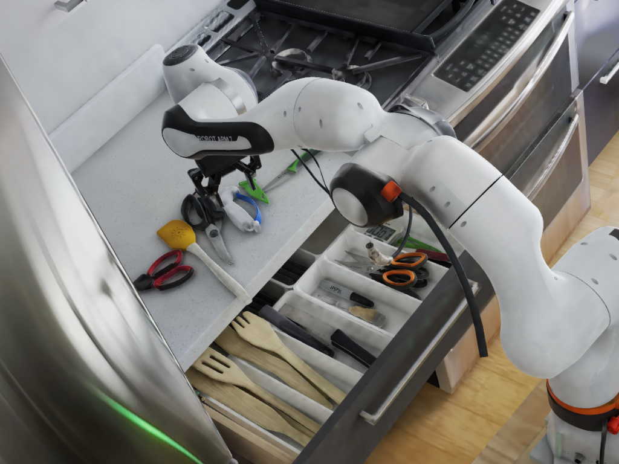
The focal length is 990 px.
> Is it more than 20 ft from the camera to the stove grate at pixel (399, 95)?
No
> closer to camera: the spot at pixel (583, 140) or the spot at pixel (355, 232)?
Comparing how far the spot at pixel (583, 140) and the spot at pixel (355, 232) are from the camera, the nearer is the spot at pixel (355, 232).
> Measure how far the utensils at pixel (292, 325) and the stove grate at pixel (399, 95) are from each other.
The 3D distance between the utensils at pixel (292, 325) and the stove grate at pixel (399, 95) comes to 1.8 ft.
